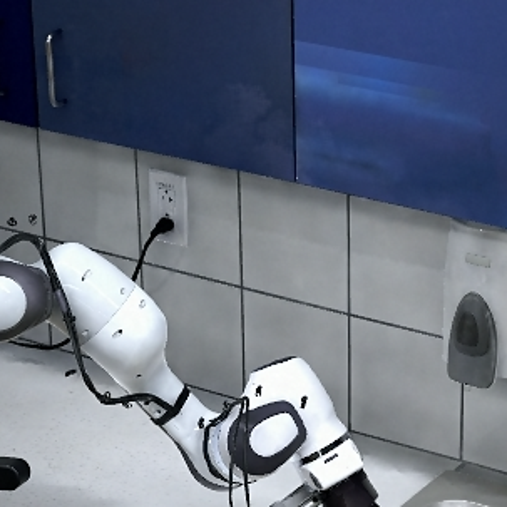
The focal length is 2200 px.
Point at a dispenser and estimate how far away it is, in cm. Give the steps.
Position in the image: (474, 342)
Edges: (472, 291), (472, 386)
Size in pixels = 386 - 291 = 95 px
Actual size ~ 14.1 cm
Depth = focal length * actual size / size in pixels = 2200 * 14.1 / 95 = 326.5 cm
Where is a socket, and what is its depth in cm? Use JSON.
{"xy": [164, 201], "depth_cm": 352.6}
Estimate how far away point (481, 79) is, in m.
2.712
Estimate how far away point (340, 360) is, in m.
3.453
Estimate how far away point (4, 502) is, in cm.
327.2
